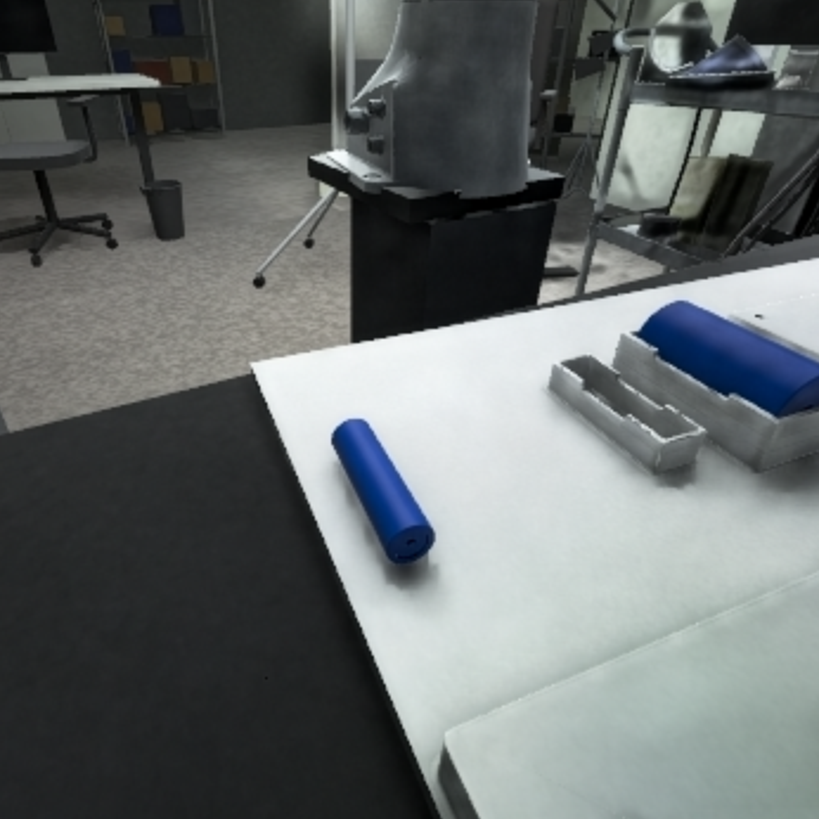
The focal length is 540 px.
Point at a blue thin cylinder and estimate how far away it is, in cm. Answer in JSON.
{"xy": [405, 519], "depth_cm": 14.4}
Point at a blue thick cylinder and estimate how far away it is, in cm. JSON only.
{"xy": [701, 337], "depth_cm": 19.7}
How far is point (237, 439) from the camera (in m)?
0.206
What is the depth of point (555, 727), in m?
0.101
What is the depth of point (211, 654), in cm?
13.4
